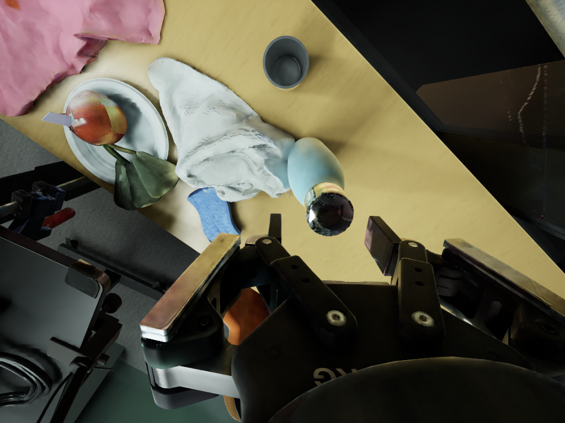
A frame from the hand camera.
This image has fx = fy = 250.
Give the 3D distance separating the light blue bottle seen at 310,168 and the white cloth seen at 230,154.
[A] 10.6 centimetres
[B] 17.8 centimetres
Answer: B
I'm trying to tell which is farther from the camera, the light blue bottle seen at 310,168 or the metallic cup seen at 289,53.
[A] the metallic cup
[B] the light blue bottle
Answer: A
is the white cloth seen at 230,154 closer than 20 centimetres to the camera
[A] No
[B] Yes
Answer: A
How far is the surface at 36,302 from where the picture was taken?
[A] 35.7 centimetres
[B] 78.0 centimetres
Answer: A
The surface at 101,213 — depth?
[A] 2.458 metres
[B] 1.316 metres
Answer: B
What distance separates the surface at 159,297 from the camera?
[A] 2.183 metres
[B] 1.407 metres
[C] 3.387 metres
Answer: B
